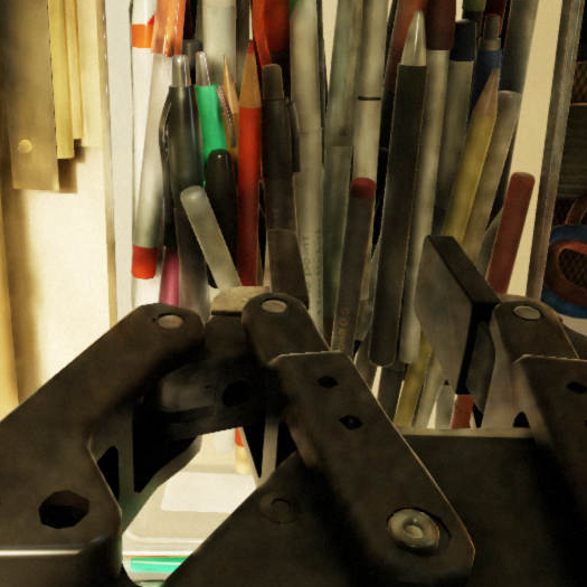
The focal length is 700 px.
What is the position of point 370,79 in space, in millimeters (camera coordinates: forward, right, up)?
(235, 26, 73)

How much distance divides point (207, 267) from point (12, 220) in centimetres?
9.2

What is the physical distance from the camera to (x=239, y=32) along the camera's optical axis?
241mm

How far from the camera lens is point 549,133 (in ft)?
0.770

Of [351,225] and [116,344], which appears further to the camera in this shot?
[351,225]

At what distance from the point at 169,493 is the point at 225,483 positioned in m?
0.024

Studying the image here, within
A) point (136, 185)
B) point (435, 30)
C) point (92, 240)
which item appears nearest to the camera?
point (435, 30)

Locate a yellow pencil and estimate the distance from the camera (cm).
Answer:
[473,143], 24.1 cm

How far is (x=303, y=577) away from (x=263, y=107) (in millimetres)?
179

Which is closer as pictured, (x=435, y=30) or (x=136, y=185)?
(x=435, y=30)

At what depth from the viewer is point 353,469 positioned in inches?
3.23

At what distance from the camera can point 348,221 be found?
0.233m

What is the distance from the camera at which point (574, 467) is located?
86 mm

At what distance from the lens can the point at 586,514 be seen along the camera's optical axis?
79 millimetres

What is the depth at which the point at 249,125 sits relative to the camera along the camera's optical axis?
230 mm

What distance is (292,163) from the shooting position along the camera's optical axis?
0.782ft

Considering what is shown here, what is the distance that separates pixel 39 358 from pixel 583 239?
23.2 cm

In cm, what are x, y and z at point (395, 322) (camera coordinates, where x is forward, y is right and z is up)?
(27.0, 3.9, -1.1)
